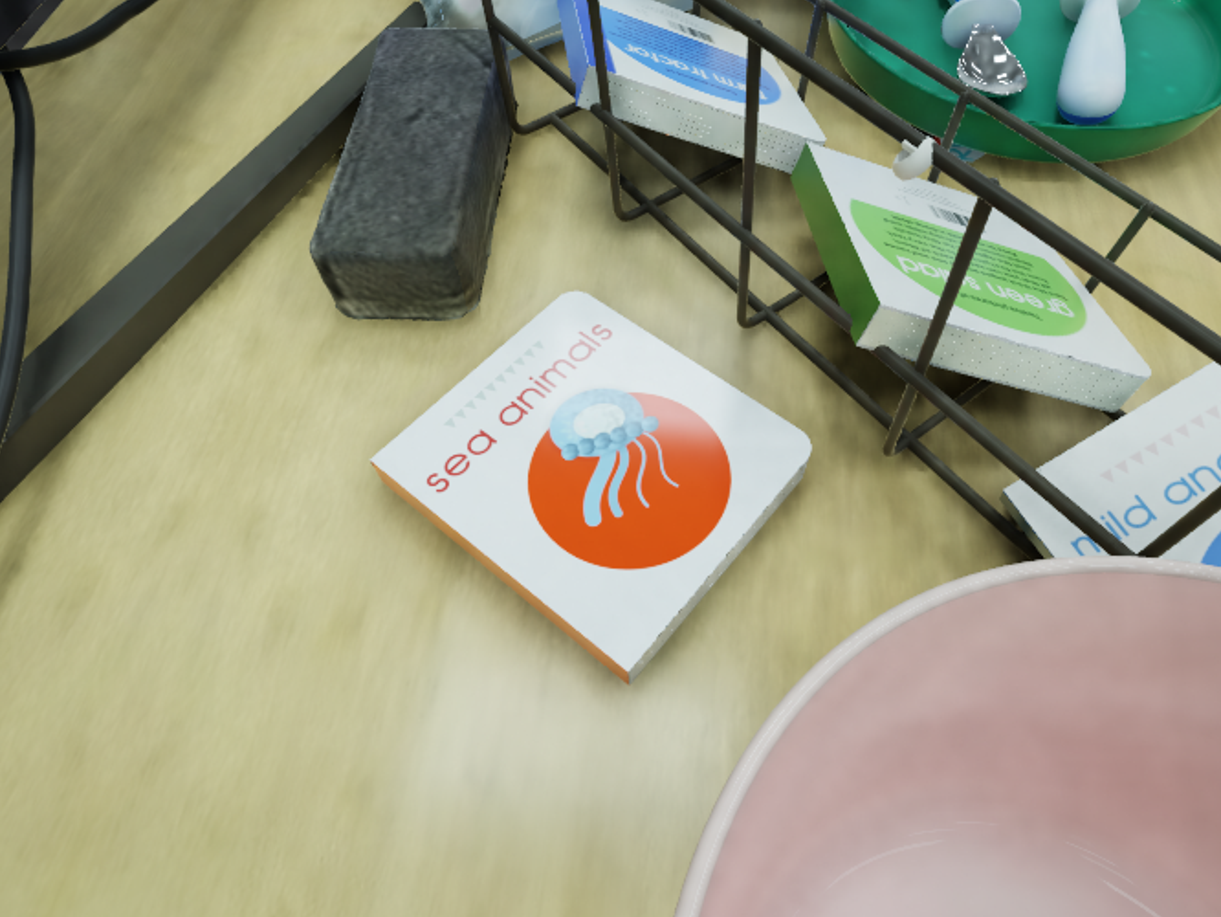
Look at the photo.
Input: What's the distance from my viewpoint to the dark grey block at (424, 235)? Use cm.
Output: 25.2 cm.
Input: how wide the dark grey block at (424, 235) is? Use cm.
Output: 5.7 cm.
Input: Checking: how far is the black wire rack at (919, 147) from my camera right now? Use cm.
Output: 15.2 cm.
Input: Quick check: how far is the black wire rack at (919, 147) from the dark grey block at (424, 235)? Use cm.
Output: 16.2 cm.
